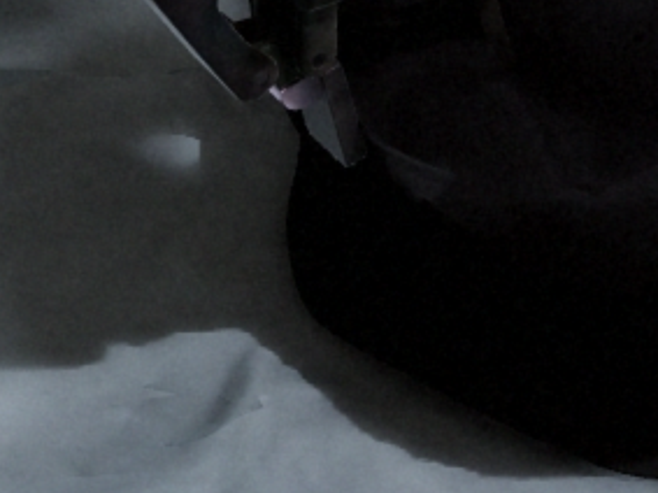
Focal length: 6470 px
(1) How far from the camera would you say the point at column 359, row 294 is?
Solution: 1.89 m.
(2) the point at column 542, row 345 further than 1 m from cam
Solution: Yep.
(3) If you measured straight from the point at column 542, row 345 to the point at column 552, row 259 with a ruler, what would you get?
Solution: 0.12 m.
(4) Tell me the distance from the camera to the point at column 614, row 263.
Solution: 1.78 m.
(5) What is the distance between the camera and the point at column 552, row 259?
Solution: 1.78 m.
